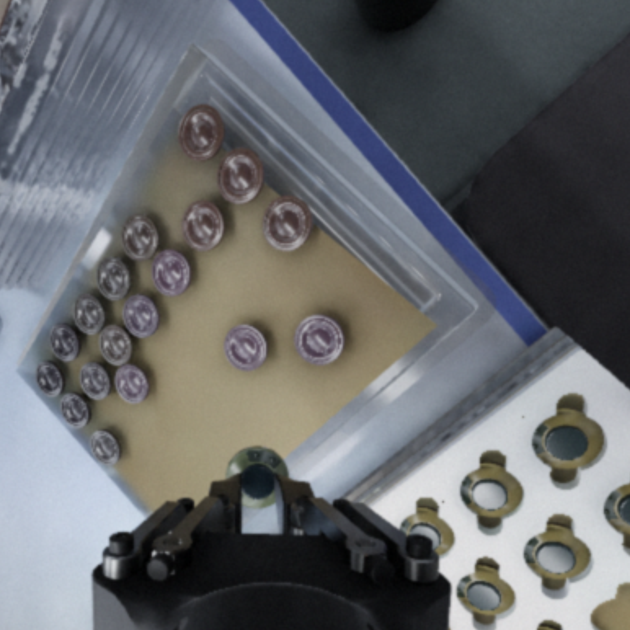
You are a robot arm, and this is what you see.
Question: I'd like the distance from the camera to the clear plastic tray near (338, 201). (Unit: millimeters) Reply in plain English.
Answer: The z-distance from the camera to the clear plastic tray near (338, 201) is 309 mm.

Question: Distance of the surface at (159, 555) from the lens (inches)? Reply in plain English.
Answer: The surface at (159, 555) appears at a camera distance of 4.1 in.

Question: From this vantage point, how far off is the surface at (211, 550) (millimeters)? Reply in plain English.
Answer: Measured from the camera, the surface at (211, 550) is 120 mm away.

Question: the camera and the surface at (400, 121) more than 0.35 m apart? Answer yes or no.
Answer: Yes

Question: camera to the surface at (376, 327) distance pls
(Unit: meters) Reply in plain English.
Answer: The surface at (376, 327) has a depth from the camera of 0.306 m.

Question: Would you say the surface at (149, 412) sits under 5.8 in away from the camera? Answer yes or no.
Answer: No

